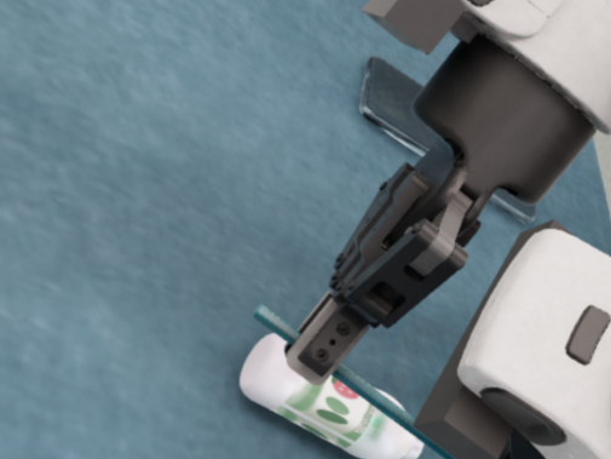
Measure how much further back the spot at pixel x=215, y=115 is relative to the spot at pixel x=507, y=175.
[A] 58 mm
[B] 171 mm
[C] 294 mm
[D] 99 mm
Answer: [C]
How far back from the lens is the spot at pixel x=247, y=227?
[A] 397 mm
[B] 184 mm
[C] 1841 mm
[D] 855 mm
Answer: [D]
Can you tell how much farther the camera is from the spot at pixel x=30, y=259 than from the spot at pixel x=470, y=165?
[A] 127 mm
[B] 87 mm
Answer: [A]
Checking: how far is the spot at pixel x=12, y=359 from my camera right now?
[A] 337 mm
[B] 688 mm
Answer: [B]
